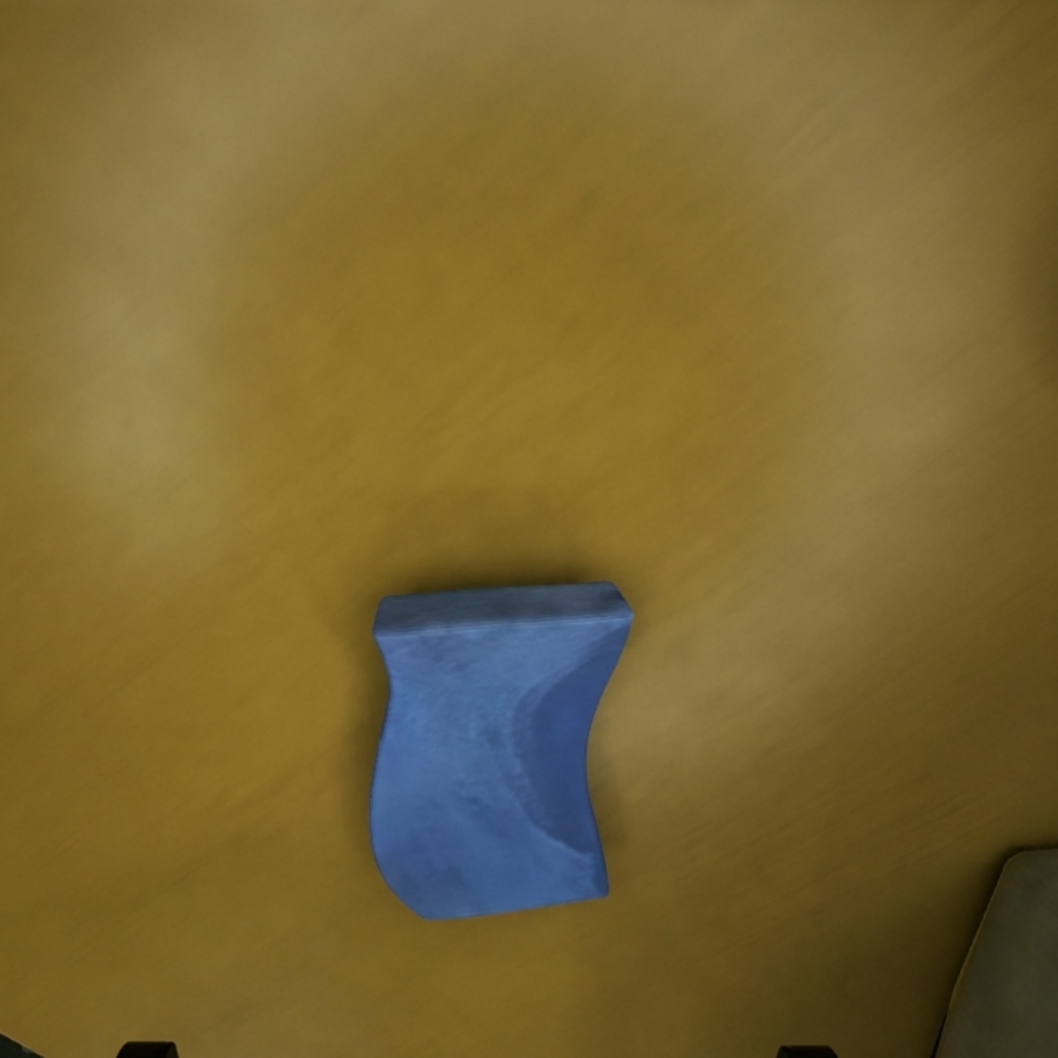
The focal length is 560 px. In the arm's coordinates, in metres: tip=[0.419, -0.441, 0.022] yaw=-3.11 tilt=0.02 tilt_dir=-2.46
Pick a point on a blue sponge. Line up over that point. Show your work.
Blue sponge: pixel (469, 790)
Where the gripper would land: (464, 737)
Error right in the picture ≈ 0.001 m
Error up in the picture ≈ -0.018 m
Picture right, in the arm's axes = (cos(yaw), sin(yaw)) = (cos(-3.11), sin(-3.11)) = (-1.000, -0.032)
Picture up, in the arm's axes = (-sin(yaw), cos(yaw)) = (0.032, -1.000)
Move = error right * picture right + error up * picture up = 0.001 * (-1.000, -0.032) + (-0.018) * (0.032, -1.000) = (-0.002, 0.018) m
New position = tip + move = (0.419, -0.441) + (-0.002, 0.018) = (0.417, -0.423) m
Distance to move = sqrt((-0.002)^2 + 0.018^2) = 0.018 m
Lined up already (within 0.02 m)? 0.018 < 0.02, so yes
